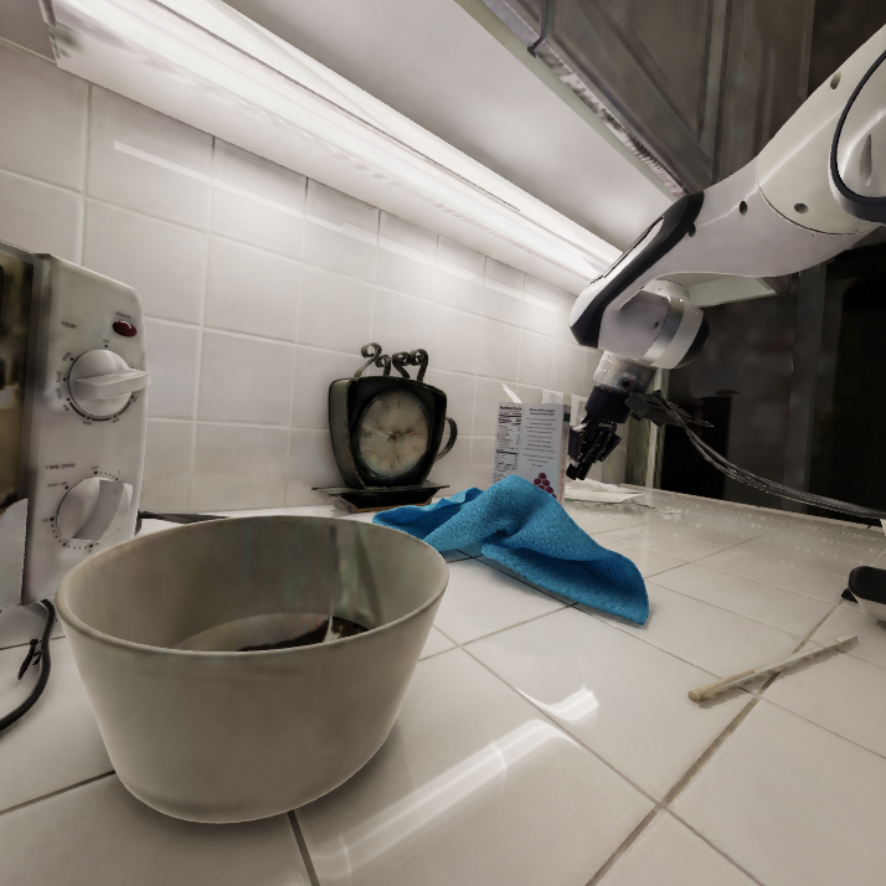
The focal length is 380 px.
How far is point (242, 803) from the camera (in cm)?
11.3
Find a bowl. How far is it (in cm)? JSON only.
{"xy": [309, 679], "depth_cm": 10.6}
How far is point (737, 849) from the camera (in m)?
0.12
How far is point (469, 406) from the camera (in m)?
0.71
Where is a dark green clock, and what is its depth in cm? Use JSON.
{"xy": [400, 422], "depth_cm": 56.7}
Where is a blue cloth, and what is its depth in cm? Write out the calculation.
Pixel: (583, 576)
Edges: (509, 568), (539, 487)
Span in pixels = sqrt((539 - 509)^2 + (568 - 487)^2) = 86 px
Actual span ≈ 7.8 cm
Distance from the camera = focal length * actual span / span in pixels = 380 * 7.8 / 86 = 34.5 cm
